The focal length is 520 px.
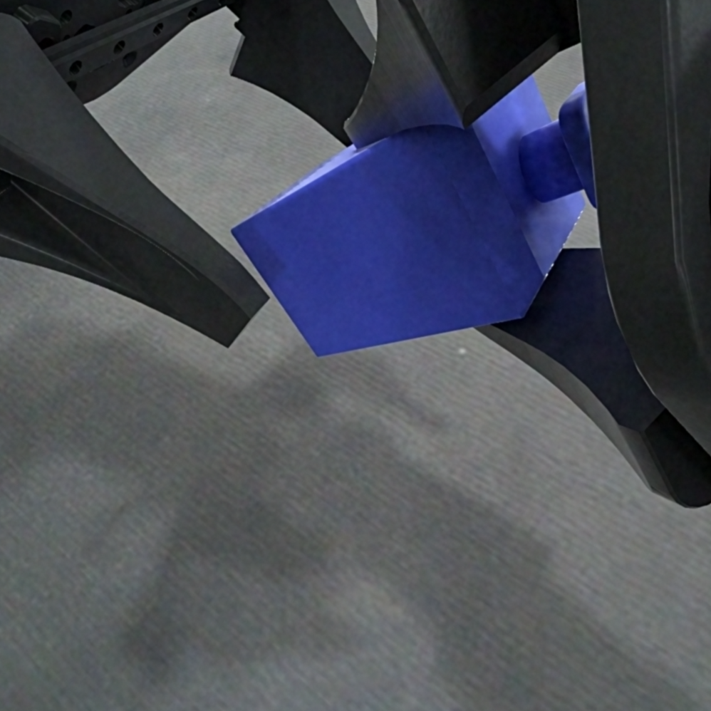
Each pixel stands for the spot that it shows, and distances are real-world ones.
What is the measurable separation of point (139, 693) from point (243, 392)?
0.437ft

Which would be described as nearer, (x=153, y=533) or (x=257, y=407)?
(x=153, y=533)

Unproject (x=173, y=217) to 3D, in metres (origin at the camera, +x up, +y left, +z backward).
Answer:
(0.029, 0.038, -0.108)

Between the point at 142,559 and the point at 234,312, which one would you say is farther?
the point at 142,559

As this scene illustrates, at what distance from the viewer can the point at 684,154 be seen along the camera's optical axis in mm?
41

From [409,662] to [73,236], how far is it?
0.625 feet

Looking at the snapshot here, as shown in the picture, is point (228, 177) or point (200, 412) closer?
point (200, 412)

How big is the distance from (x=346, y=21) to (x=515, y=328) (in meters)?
0.110

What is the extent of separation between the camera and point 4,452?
25.6 centimetres

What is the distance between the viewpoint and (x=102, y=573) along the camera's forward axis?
0.737ft

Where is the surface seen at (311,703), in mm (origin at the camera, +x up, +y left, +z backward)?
(-132, 17, -199)

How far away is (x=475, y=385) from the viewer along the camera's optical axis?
267 millimetres

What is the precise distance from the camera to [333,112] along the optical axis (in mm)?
179

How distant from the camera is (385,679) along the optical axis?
0.202 meters

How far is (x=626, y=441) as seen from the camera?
0.278 feet

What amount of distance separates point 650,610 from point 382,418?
5.27 inches

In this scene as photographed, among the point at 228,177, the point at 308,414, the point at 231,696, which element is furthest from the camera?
the point at 228,177

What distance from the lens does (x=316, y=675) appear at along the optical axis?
0.204 m

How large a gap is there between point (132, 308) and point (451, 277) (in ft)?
0.786

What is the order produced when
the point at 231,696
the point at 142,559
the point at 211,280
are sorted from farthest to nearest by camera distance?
the point at 142,559, the point at 231,696, the point at 211,280

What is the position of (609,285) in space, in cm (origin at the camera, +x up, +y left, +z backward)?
(0.7, -2.4, -5.0)

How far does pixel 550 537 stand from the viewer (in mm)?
228
